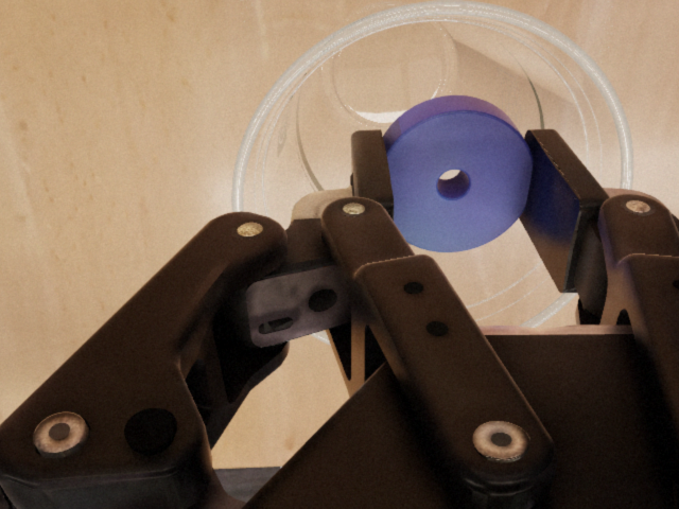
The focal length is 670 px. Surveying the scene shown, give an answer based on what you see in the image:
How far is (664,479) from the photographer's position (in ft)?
0.234

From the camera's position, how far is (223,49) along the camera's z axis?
0.241 meters

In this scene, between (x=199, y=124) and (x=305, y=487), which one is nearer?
(x=305, y=487)

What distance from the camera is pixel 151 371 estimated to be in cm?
8.2

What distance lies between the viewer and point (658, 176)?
275mm

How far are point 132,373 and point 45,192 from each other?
0.699 ft

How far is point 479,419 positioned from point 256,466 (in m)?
0.311

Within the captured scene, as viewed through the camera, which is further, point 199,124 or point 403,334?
point 199,124

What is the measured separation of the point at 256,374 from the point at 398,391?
39 millimetres

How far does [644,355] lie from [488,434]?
0.095ft

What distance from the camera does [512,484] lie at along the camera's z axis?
0.064 meters

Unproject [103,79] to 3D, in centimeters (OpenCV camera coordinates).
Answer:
(-8.6, -6.4, 24.6)

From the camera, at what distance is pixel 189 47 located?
0.789 feet

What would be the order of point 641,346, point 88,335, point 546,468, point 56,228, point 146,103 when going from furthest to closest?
1. point 88,335
2. point 56,228
3. point 146,103
4. point 641,346
5. point 546,468

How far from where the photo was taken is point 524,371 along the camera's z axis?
8.5cm

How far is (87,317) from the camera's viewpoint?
11.92 inches

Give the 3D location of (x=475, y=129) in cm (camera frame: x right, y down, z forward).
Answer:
(3.0, -2.7, 14.6)

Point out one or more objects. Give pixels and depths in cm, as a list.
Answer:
- blue ring [498, 165]: 15.1 cm
